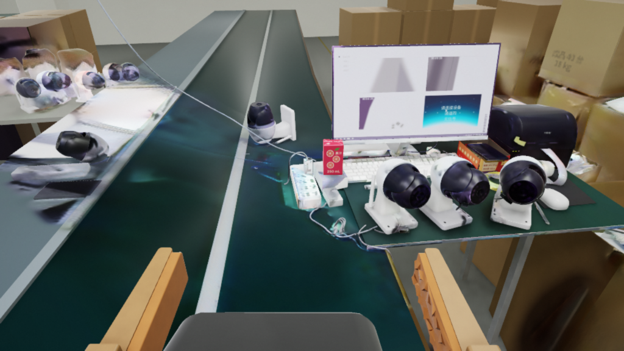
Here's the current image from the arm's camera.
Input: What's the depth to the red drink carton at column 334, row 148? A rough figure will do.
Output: Looks like 122 centimetres.
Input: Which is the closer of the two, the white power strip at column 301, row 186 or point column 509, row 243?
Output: I'd say the white power strip at column 301, row 186.
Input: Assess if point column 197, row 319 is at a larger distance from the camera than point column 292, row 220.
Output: no
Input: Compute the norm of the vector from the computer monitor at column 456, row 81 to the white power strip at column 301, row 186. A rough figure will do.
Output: Looks like 62 centimetres.
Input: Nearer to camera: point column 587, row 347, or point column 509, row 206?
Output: Point column 509, row 206 sits closer.
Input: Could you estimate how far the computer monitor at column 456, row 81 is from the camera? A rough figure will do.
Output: Around 125 centimetres.
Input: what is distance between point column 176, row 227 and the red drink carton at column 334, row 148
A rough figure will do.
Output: ~54 centimetres
